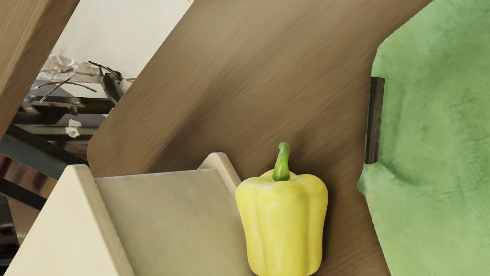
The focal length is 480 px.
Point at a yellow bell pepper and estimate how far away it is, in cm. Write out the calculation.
Position in the image: (291, 240)
Edge pixels: (238, 208), (326, 208)
Size in the image = 326 - 238 = 88 px
Physical size: about 4.8 cm
Depth = focal length * physical size / size in the image = 480 * 4.8 / 88 = 26.2 cm
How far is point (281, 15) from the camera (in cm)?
29.7
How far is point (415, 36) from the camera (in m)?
0.234
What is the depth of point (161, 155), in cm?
38.1
